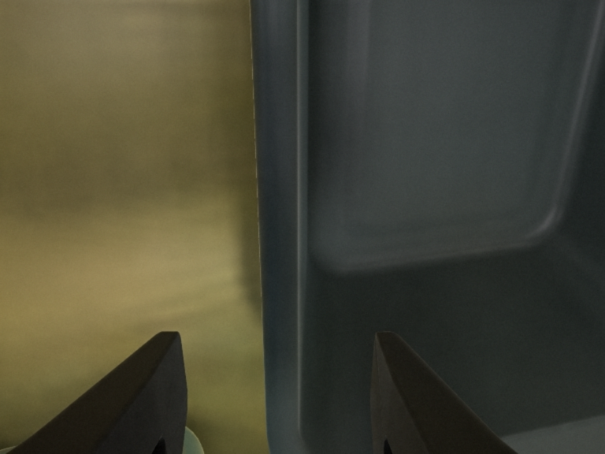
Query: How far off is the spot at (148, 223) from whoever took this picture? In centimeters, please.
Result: roughly 16.7 cm
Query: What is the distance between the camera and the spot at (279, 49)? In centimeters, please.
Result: roughly 9.2 cm
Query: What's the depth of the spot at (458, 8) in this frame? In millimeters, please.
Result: roughly 156 mm
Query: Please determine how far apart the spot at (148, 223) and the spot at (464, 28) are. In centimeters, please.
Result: roughly 9.6 cm
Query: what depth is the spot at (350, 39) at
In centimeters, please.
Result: roughly 15.4 cm
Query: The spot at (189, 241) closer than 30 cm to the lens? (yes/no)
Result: yes
